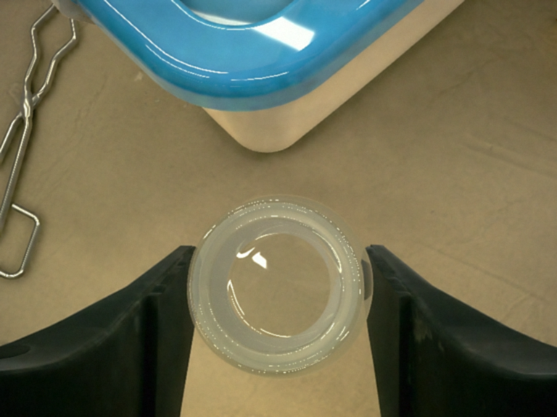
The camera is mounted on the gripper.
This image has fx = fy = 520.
the small clear glass beaker at <262, 287> range from camera - 169 mm
the point at <72, 65> distance from viewpoint - 368 mm
depth of the point at <64, 367> - 68 mm
3D dist the point at <72, 65> to the small clear glass beaker at <262, 287> - 276 mm
dist the point at <454, 178> to the point at <64, 367> - 316 mm
the point at <75, 259> / the point at <217, 174> distance - 111 mm
which farther the point at <265, 11> or the point at <61, 390> - the point at <265, 11>
